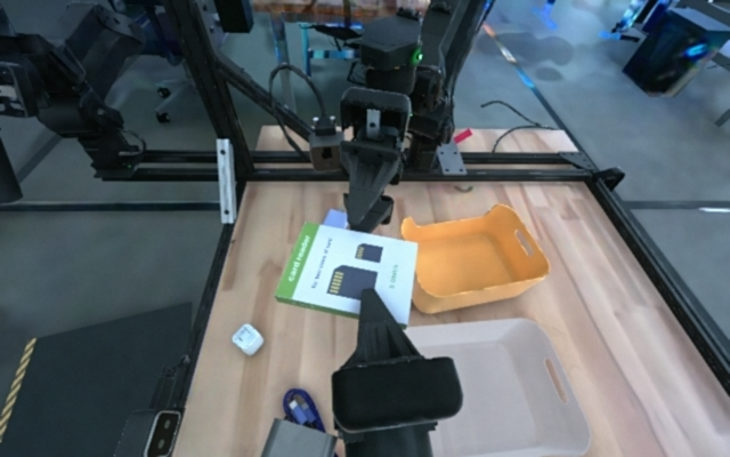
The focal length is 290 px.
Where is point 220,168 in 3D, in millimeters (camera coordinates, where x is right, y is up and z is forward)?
(-254, 105, 515)

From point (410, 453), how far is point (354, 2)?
1.540m

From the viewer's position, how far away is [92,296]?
4.250 ft

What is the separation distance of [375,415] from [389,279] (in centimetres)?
13.7

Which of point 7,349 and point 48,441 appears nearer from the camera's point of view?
point 48,441

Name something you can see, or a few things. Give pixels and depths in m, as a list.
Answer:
- blue bundled cord (309,414): 0.360 m
- small white block (243,335): 0.388 m
- white printed box (330,278): 0.256 m
- orange bin (478,243): 0.529 m

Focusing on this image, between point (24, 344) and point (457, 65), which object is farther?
point (24, 344)

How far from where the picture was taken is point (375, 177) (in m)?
0.280

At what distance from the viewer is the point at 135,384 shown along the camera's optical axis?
1092 millimetres

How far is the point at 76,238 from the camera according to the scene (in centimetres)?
146.8

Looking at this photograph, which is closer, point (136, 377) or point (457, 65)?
point (457, 65)

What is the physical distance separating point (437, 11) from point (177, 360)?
4.537 ft

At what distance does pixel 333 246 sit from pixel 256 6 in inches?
55.33

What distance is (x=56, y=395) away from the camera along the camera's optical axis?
3.477 ft

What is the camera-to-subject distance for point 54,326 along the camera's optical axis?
3.982 ft

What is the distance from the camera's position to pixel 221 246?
51.0 cm

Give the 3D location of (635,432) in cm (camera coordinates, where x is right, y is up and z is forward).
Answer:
(34.3, -25.8, 37.0)

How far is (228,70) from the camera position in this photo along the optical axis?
0.421m
